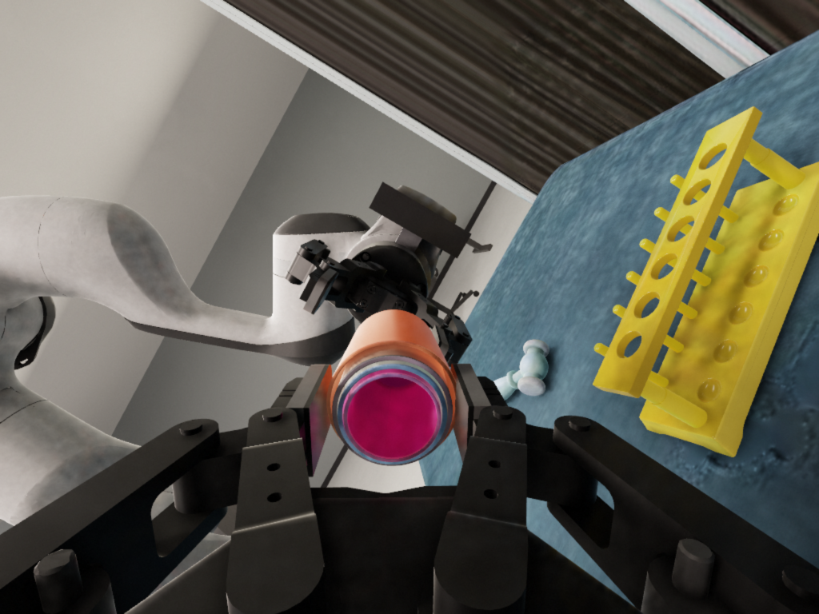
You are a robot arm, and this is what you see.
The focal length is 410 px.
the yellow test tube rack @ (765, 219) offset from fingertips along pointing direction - 18.9 centimetres
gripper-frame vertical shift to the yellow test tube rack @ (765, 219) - 5.8 centimetres up
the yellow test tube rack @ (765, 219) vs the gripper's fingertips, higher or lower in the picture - higher
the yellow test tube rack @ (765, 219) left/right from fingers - 29.6 centimetres right
